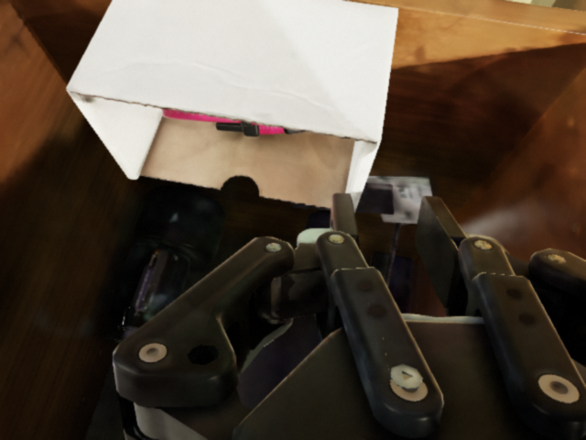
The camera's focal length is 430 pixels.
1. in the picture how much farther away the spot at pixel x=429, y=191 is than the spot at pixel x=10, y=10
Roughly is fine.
About 10cm
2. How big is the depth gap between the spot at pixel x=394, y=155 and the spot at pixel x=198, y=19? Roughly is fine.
About 12cm
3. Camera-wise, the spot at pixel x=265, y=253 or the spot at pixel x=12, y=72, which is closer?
The spot at pixel x=265, y=253
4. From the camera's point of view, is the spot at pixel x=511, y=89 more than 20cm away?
Yes
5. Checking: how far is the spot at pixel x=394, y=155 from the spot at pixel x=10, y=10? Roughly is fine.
About 28cm
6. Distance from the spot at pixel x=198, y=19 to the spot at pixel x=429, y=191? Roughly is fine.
About 24cm
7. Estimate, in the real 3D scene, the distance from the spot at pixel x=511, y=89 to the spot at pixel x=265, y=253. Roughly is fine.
About 21cm
